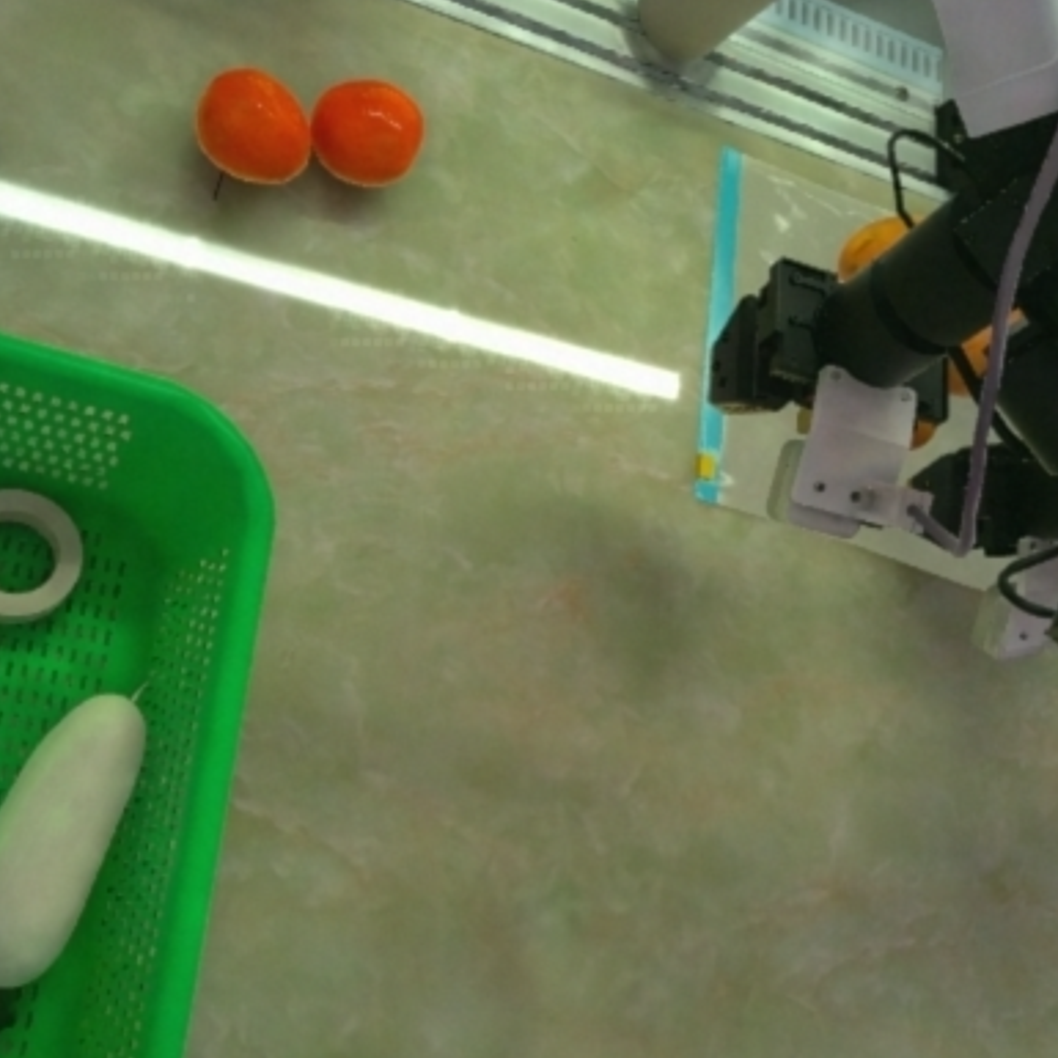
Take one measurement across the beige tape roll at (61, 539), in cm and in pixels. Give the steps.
Actual size ≈ 6.3 cm
Edges: (12, 489), (12, 623)
Size in the image = 623 - 489 = 134 px
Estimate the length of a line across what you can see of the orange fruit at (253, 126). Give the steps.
Actual size ≈ 5.8 cm
Edges: (198, 140), (304, 114)
Size in the image = sqrt((304 - 198)^2 + (140 - 114)^2) = 109 px
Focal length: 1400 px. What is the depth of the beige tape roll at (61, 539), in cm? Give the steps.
Depth = focal length * actual size / size in the image = 1400 * 6.3 / 134 = 65.8 cm
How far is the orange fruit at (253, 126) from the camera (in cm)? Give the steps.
Depth = focal length * actual size / size in the image = 1400 * 5.8 / 109 = 74.5 cm
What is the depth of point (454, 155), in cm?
83.4
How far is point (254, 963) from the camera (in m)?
0.675
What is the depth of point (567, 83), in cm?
88.3
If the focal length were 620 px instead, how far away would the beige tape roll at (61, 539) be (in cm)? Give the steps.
Depth = focal length * actual size / size in the image = 620 * 6.3 / 134 = 29.1 cm
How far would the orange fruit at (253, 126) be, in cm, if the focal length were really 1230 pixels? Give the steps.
Depth = focal length * actual size / size in the image = 1230 * 5.8 / 109 = 65.4 cm
